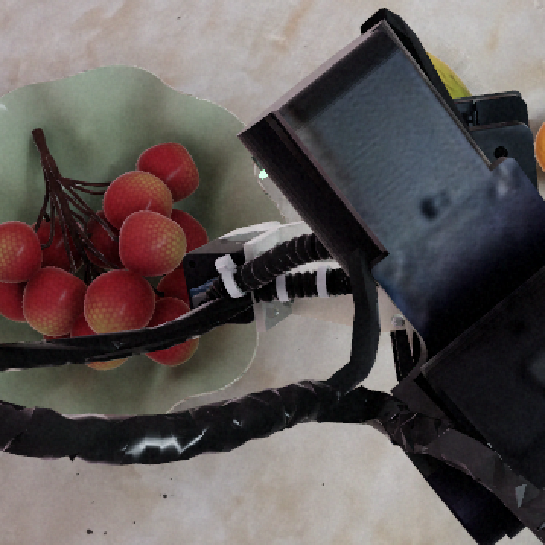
Is the point at (6, 483) less than 100 cm from the camera?
=> Yep
What's the camera's distance to the point at (497, 87)? Use a full sentence.
=> The z-distance from the camera to the point at (497, 87) is 63.4 cm.
What distance separates the point at (434, 194) from the camera? Tell me briefly.
=> The depth of the point at (434, 194) is 26.5 cm.
What distance separates the point at (370, 533) from the point at (107, 41)? Use a full sentence.
=> In the real scene, the point at (370, 533) and the point at (107, 41) are separated by 37.0 cm, point to point.
Depth to the point at (134, 114), please. Use a full sentence.
=> The camera sees the point at (134, 114) at a depth of 62.8 cm.
closer one? the point at (370, 533) / the point at (358, 349)
Use a full sentence.
=> Checking the point at (370, 533) against the point at (358, 349), the one with less depth is the point at (358, 349).
Tell me the distance from the viewpoint to the point at (107, 41). Use a full sentence.
=> Judging by eye, the point at (107, 41) is 67.8 cm from the camera.
